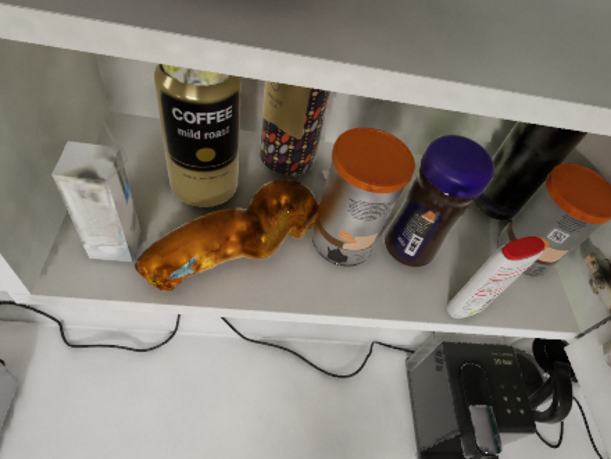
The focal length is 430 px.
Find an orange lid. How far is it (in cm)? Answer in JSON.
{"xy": [354, 149], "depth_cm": 38.6}
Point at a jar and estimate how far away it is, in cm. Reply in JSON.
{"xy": [197, 137], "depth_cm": 39.5}
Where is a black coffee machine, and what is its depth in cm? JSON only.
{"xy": [467, 406], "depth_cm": 86.8}
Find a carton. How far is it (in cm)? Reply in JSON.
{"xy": [97, 187], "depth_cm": 33.6}
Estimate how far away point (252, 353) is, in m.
1.090
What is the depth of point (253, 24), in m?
0.232
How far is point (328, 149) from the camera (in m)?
0.574
